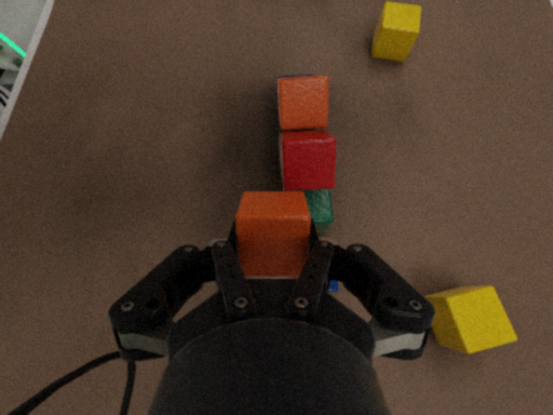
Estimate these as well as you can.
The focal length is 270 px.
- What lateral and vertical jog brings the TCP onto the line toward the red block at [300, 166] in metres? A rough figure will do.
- 0.02 metres to the right / 0.03 metres up.
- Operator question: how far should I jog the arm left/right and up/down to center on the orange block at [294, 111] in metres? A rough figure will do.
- 0.02 metres to the right / 0.08 metres up.
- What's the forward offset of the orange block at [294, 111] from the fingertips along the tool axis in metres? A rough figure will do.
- 0.10 metres.
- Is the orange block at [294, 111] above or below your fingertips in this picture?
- Above.
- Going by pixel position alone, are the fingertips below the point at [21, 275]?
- No.
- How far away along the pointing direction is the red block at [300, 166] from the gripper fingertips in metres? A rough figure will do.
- 0.06 metres.
